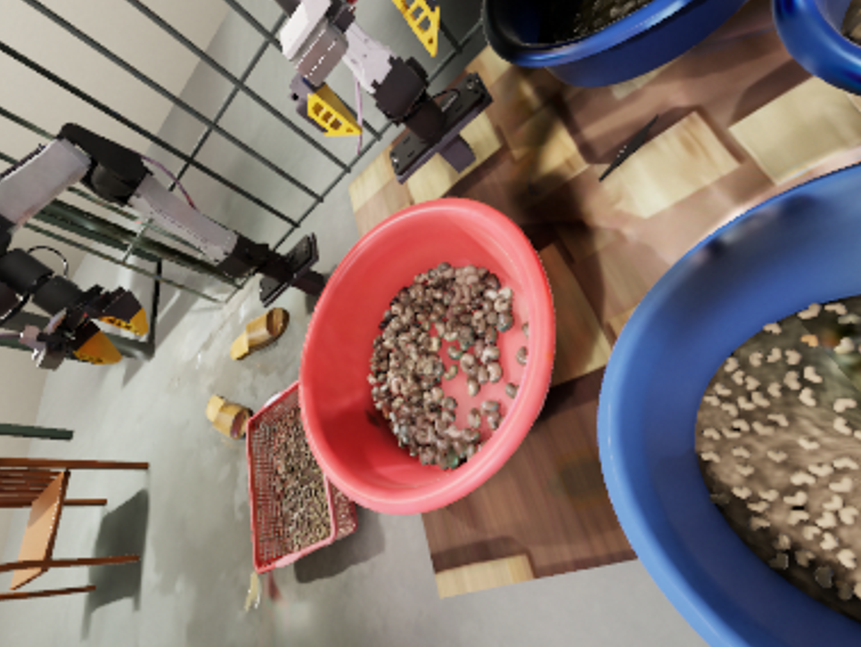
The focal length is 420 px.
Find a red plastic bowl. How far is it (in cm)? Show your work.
Position in the image: (470, 231)
Endpoints: (355, 503), (500, 213)
Apparent span = sqrt((500 - 355)**2 + (503 - 213)**2) = 324 px
Real span ~ 43.4 cm
Distance from the camera = focal length * real span / apparent span = 420 * 43.4 / 324 = 56.3 cm
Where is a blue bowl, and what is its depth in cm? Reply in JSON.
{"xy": [839, 228], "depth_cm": 34.6}
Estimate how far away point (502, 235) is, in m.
0.53
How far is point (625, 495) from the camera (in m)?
0.36
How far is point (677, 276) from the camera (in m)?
0.38
